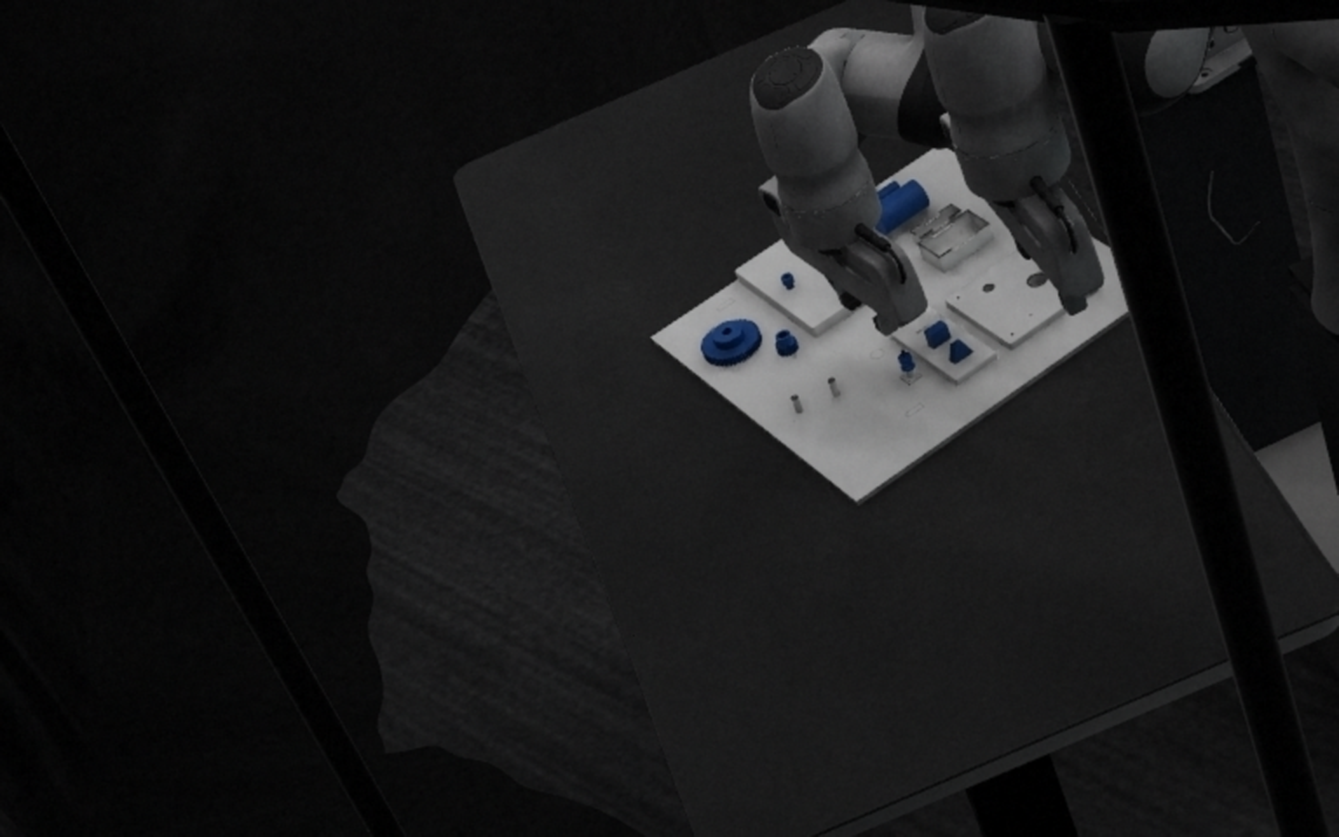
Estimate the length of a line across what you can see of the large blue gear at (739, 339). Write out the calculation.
Physical span ≈ 6.3 cm
Edges: (703, 355), (759, 331)
Span in the image = √((759 - 703)² + (355 - 331)²) = 61 px
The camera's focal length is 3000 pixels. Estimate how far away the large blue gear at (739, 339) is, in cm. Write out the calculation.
Distance from the camera = focal length · physical span / span in the image = 3000 · 6.3 / 61 = 309.8 cm
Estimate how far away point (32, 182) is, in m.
1.90
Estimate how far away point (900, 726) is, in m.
2.60
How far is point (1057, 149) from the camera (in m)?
2.39
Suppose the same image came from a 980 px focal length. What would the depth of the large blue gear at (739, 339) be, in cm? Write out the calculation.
Distance from the camera = focal length · physical span / span in the image = 980 · 6.3 / 61 = 101.2 cm
